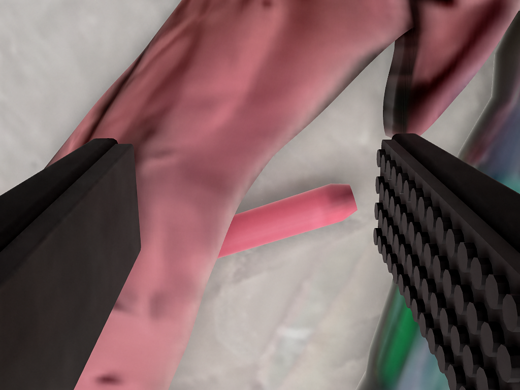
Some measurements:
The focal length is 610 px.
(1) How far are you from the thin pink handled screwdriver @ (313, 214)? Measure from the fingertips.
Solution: ~4.0 cm.
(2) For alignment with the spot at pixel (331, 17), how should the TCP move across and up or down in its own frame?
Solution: 1.6 cm to the right, 3.1 cm up.
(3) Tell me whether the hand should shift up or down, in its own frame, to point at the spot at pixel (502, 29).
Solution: Up.
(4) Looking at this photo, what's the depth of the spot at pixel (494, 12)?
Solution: ~12.3 cm.
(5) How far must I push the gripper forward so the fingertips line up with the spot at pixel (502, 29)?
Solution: ~2.0 cm.
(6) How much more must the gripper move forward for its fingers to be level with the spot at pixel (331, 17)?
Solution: ~2.3 cm.
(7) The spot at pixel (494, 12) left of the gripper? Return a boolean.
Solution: False
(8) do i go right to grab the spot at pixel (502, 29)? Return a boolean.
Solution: True
